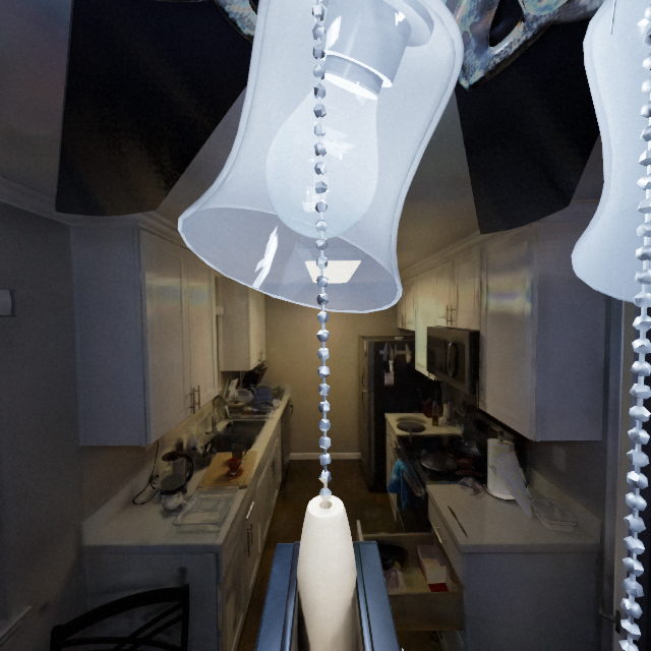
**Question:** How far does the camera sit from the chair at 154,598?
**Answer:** 1.176 meters

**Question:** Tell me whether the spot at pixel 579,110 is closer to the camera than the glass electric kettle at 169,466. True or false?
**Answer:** True

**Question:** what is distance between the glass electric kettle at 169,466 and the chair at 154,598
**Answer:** 0.604 meters

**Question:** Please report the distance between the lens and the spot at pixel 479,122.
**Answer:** 0.291 meters

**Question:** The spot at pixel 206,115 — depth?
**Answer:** 0.305 meters

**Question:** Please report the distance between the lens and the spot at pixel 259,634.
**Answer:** 0.059 meters

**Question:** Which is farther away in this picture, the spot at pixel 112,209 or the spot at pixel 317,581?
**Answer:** The spot at pixel 112,209

